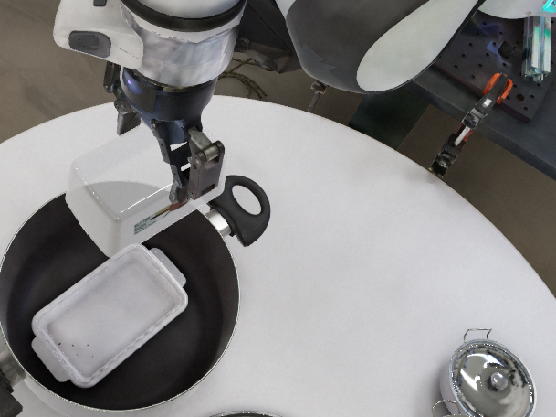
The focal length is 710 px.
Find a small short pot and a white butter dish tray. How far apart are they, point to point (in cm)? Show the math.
Small short pot: at (450, 390), depth ≈ 79.0 cm
White butter dish tray: at (101, 331), depth ≈ 78.9 cm
Offset in the image plane ≈ 39.3 cm
Depth offset = 79.0 - 78.9 = 0.1 cm
Distance = √(offset in the image plane² + depth offset²) = √(39.3² + 0.1²) = 39.3 cm
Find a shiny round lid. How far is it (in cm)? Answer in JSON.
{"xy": [498, 396], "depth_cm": 77.1}
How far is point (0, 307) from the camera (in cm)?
70.6
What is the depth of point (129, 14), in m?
0.48
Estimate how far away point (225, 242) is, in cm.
75.6
